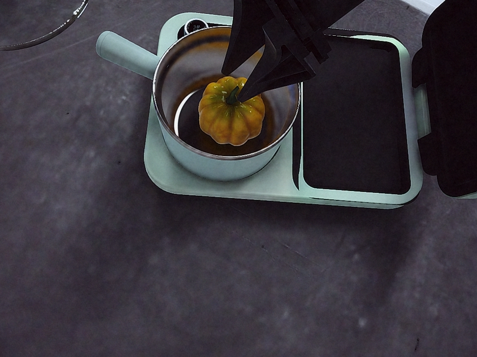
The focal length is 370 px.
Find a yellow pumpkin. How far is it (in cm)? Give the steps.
Location: (239, 119)
Opposite edges: (198, 108), (264, 113)
Span in pixels = √((264 - 198)² + (113 - 108)²) = 66 px
True span ≈ 7.9 cm
Depth = focal length × true span / span in pixels = 370 × 7.9 / 66 = 44.3 cm
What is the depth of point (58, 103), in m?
0.52
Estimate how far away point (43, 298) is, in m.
0.45
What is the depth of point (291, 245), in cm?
49.9
